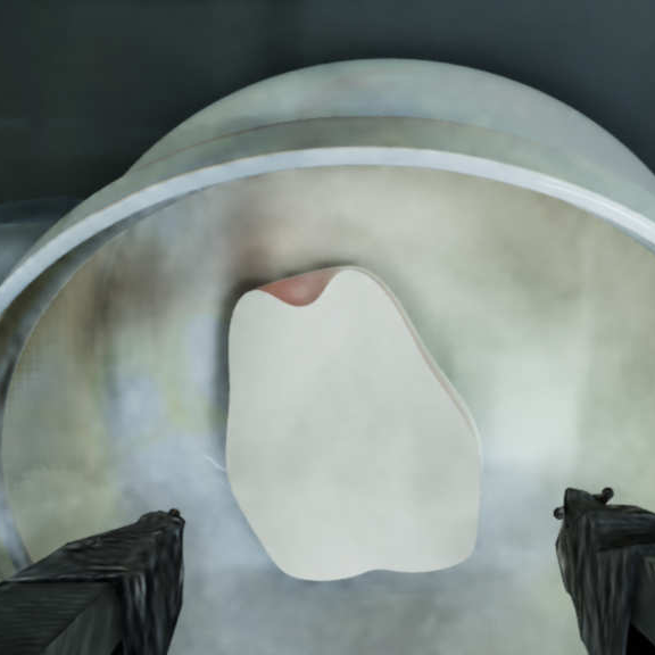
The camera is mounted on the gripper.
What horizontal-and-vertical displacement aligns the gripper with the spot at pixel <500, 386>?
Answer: Right: 2.5 centimeters, up: 0.2 centimeters
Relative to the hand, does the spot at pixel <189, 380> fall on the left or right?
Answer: Left
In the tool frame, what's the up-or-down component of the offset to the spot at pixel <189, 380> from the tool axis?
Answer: Up: 0.2 centimeters
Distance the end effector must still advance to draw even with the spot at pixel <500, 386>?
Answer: Approx. 3.7 centimeters
